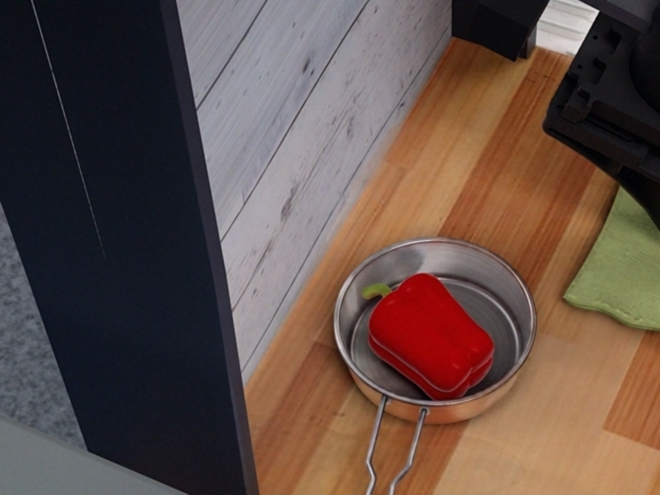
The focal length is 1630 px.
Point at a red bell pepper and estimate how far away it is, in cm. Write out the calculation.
Location: (414, 348)
Edges: (378, 284), (470, 387)
Size in the image = √((470 − 378)² + (387 − 284)²) = 138 px
Actual size ≈ 6.9 cm
Depth = focal length × actual size / size in the image = 1630 × 6.9 / 138 = 81.5 cm
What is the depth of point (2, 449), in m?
0.53
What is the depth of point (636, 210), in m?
0.85
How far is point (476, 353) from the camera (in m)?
0.77
